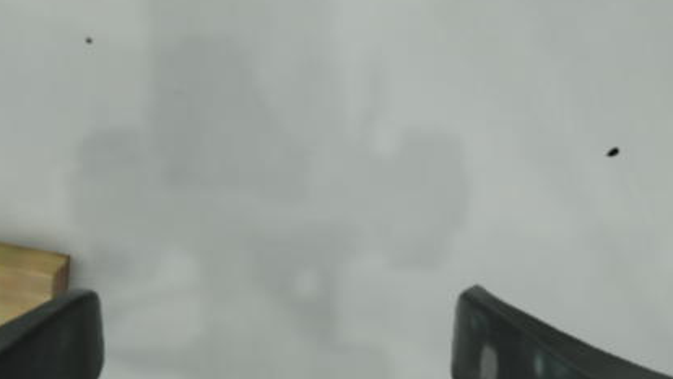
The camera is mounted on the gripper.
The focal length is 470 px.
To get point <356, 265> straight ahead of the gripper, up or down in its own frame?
down
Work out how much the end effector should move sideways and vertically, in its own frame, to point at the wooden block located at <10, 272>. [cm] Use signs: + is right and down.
-10.1, +1.1
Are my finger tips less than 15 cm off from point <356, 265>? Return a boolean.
true
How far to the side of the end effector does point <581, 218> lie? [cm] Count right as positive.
+11.4
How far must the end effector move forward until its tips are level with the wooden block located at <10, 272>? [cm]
5.4
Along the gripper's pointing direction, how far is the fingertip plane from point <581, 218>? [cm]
6.6
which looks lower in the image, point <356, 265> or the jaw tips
the jaw tips
